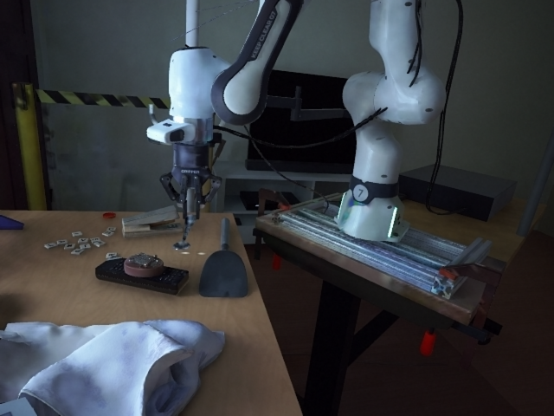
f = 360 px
What's the camera's distance to the black remote seen at (114, 269)? Give it in mm. Answer in a sentence.
I'd say 644 mm.
Range to the round wooden kalimba seen at (132, 265)? Give it in mm. Tell me briefly.
632 mm.
The spatula seen at (220, 278) is how far from the camera? Give it in mm. Tell me briefly.
About 677 mm.
